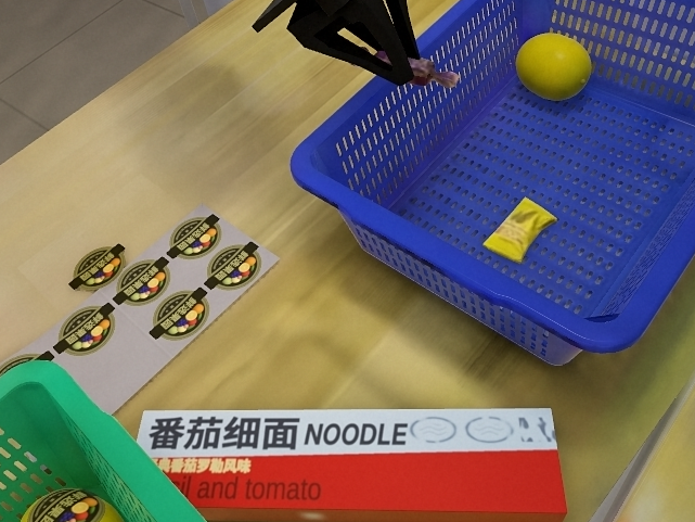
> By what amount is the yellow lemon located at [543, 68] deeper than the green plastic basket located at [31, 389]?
19.6 cm
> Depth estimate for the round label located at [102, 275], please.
56.9 cm
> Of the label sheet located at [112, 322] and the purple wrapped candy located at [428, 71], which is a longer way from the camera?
the label sheet
